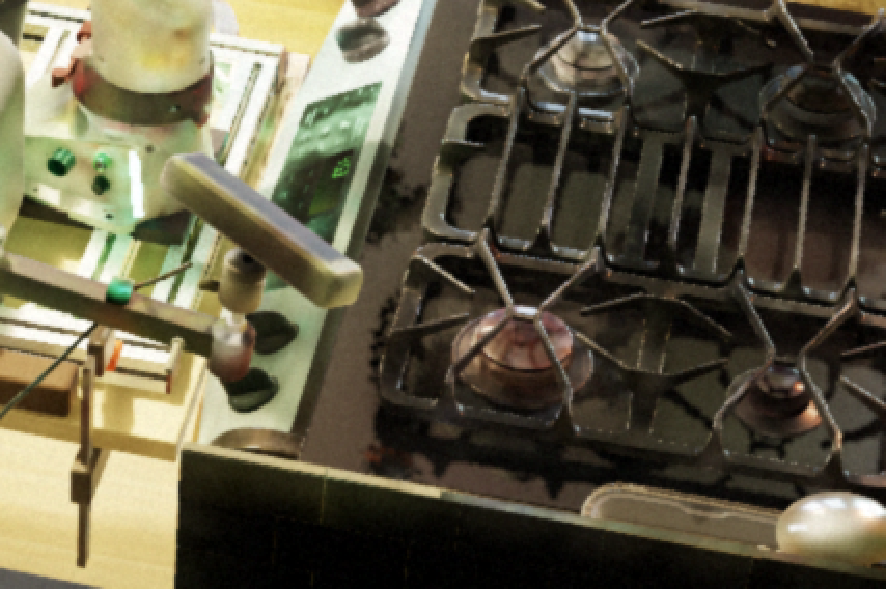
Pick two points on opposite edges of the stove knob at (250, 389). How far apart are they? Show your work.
Physical span ≈ 4.8 cm
Edges: (228, 399), (277, 378)
Apparent span = √((277 - 228)² + (399 - 378)²) = 53 px
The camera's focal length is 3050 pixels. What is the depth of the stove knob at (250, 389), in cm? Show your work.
Depth = focal length × physical span / apparent span = 3050 × 4.8 / 53 = 276.2 cm
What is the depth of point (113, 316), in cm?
226.8
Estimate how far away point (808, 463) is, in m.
2.61
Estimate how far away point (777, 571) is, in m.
2.12
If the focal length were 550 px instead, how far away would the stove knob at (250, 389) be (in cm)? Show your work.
Depth = focal length × physical span / apparent span = 550 × 4.8 / 53 = 49.8 cm
